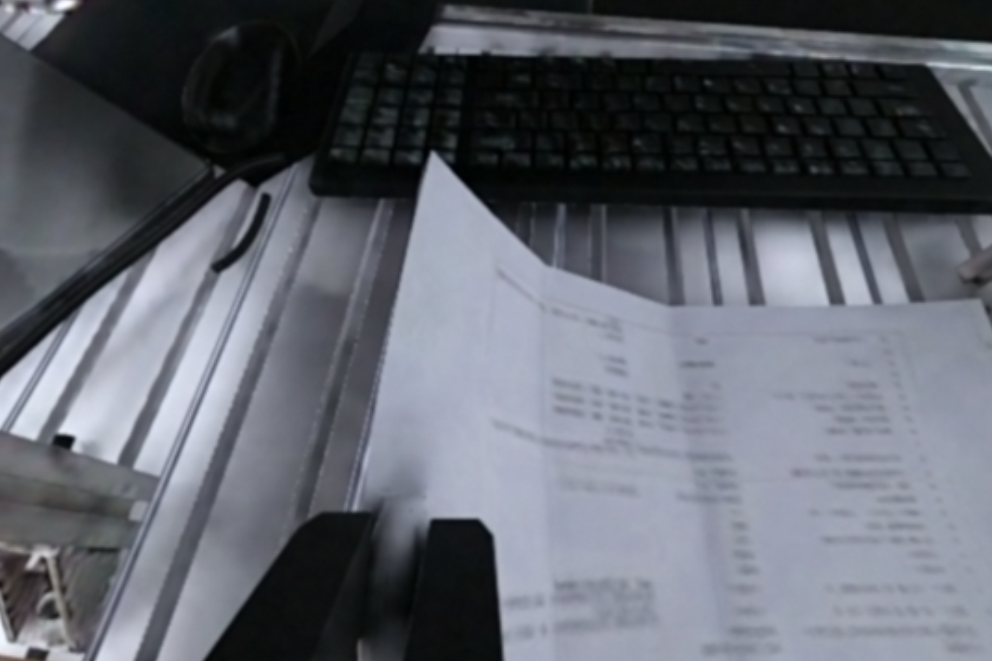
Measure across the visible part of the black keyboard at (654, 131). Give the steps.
True size: about 37.1 cm
Edge pixels: (327, 122), (980, 140)
Size in pixels = sqrt((980 - 327)^2 + (140 - 122)^2) = 653 px
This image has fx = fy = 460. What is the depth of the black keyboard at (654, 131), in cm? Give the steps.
Distance = focal length * true size / size in pixels = 460 * 37.1 / 653 = 26.1 cm
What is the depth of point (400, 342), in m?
0.12
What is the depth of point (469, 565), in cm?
6.5
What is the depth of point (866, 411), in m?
0.20
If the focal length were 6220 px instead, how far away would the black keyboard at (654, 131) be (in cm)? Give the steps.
Distance = focal length * true size / size in pixels = 6220 * 37.1 / 653 = 353.4 cm
